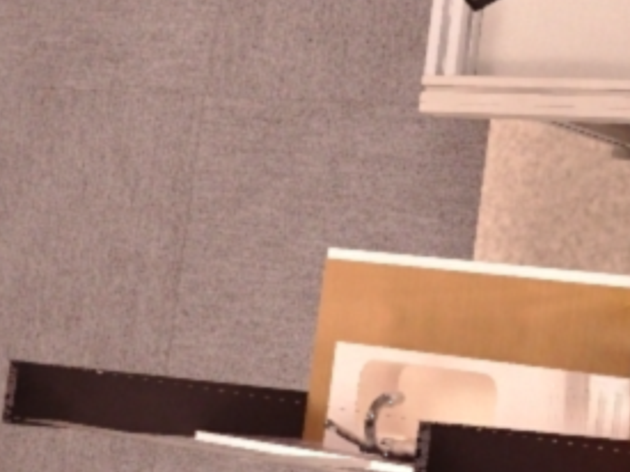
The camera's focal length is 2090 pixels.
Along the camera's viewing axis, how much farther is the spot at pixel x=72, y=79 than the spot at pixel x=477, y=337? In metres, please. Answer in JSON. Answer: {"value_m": 0.99}
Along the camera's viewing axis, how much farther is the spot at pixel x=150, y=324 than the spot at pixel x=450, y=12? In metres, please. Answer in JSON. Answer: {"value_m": 0.87}
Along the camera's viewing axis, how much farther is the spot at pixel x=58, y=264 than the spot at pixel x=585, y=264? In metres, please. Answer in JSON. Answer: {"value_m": 0.53}
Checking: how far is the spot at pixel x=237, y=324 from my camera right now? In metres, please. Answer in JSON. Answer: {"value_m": 2.99}
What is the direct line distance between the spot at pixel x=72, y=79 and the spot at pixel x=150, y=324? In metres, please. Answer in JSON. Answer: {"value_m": 0.42}
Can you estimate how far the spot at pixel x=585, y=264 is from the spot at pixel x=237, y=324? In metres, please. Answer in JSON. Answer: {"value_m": 0.56}
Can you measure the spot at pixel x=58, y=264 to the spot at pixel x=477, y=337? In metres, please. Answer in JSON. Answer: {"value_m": 1.12}
